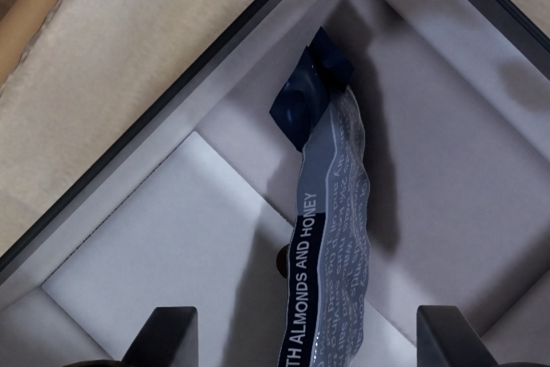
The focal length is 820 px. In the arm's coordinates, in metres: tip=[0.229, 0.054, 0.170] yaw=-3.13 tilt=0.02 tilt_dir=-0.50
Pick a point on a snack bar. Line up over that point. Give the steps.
Snack bar: at (321, 346)
Going straight down, the gripper lands at: (307, 271)
Offset right in the image: about 0.003 m
Offset up in the image: about -0.017 m
Image right, in the arm's axes = (cos(yaw), sin(yaw)) = (cos(-3.13), sin(-3.13)) = (-1.000, -0.012)
Image up, in the arm's axes = (-sin(yaw), cos(yaw)) = (0.012, -1.000)
Move = offset right * image right + offset up * image up = 0.003 * (-1.000, -0.012) + (-0.017) * (0.012, -1.000) = (-0.003, 0.017) m
Goal = tip + move = (0.229, 0.054) + (-0.003, 0.017) = (0.226, 0.071) m
Length of the move = sqrt((-0.003)^2 + 0.017^2) = 0.017 m
Lined up to begin with (within 0.02 m)? 0.017 < 0.02, so yes
